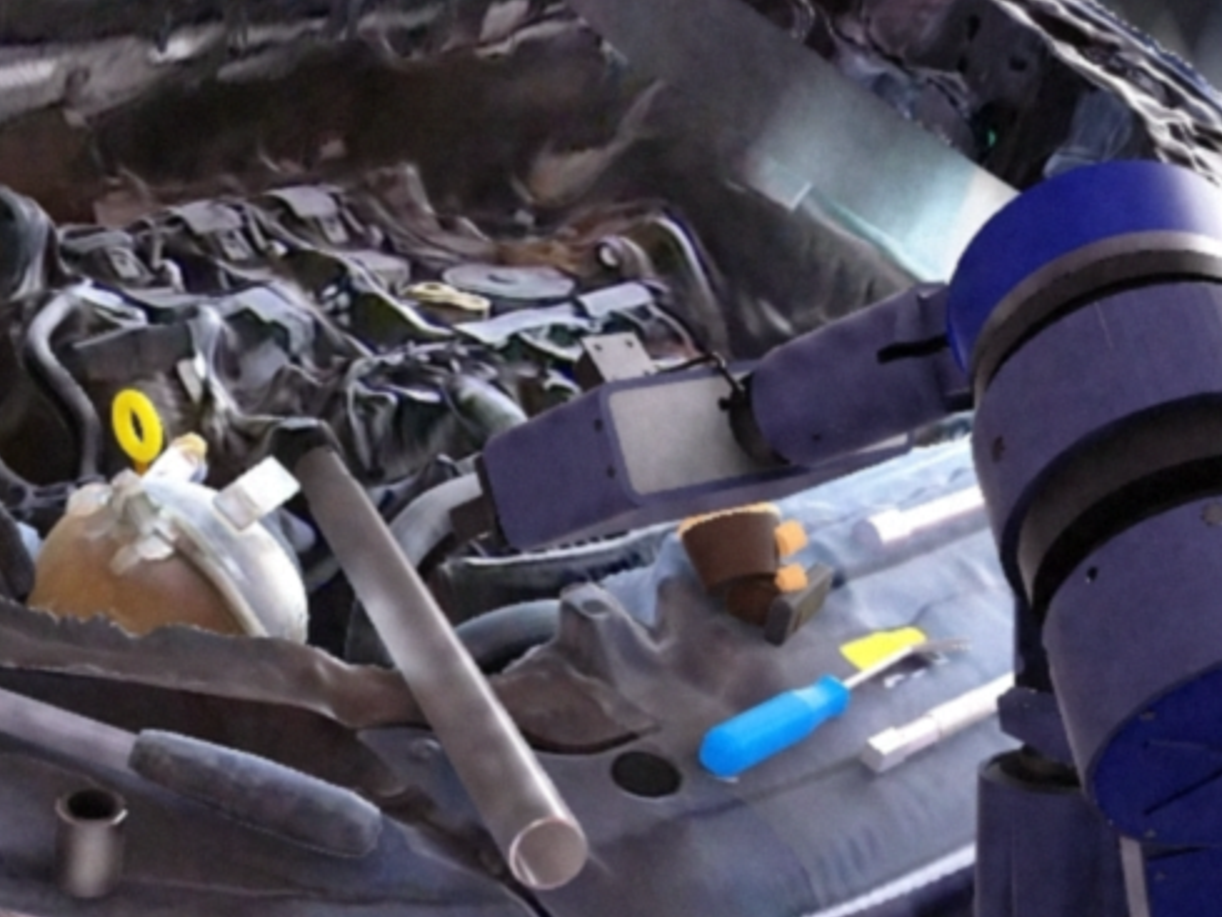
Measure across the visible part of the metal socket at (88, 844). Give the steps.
Real size ≈ 4.5 cm
Edge pixels: (84, 896), (93, 784)
Apparent size = √((93 − 84)² + (896 − 784)²) = 112 px
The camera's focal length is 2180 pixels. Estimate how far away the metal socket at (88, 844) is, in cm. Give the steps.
Distance from the camera = focal length × real size / apparent size = 2180 × 4.5 / 112 = 87.6 cm
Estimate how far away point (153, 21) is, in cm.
153.3
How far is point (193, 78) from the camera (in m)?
1.616
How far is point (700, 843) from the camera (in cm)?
102.5
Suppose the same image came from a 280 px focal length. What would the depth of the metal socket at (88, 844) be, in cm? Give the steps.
Distance from the camera = focal length × real size / apparent size = 280 × 4.5 / 112 = 11.2 cm
